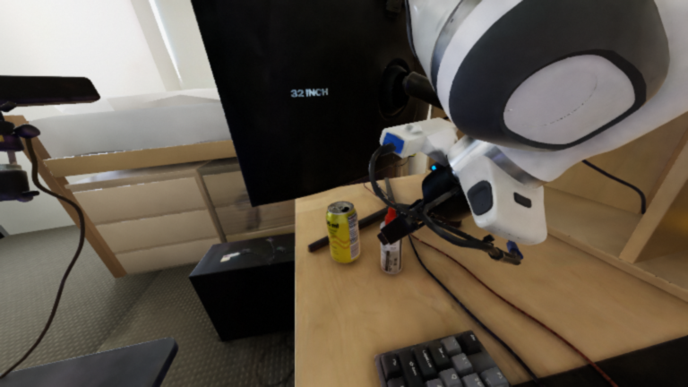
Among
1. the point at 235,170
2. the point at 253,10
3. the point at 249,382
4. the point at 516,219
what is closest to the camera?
the point at 516,219

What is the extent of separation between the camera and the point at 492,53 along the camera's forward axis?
0.105 meters

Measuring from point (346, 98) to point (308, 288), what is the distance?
15.08 inches

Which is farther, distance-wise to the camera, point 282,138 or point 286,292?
point 286,292

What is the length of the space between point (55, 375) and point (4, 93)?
39.7 cm

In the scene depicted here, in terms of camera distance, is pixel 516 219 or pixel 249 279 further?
pixel 249 279

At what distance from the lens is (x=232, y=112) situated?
1.153 feet

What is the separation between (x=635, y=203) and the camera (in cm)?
48.0

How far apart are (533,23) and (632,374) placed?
0.397 meters

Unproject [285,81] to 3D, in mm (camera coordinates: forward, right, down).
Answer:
(346, -101, -194)

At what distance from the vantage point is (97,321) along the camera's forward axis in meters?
1.227

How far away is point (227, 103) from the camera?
1.129 feet

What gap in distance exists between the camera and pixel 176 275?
1529 mm

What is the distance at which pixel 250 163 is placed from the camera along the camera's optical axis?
0.399 metres

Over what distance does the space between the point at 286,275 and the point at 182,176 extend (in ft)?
3.526

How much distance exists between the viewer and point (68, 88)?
0.261 metres

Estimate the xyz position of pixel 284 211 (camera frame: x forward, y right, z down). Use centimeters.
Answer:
(158.5, -47.0, 14.5)

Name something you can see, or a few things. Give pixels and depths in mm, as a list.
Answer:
- black cable [539,383]: 224 mm
- yellow drink can [348,245]: 406 mm
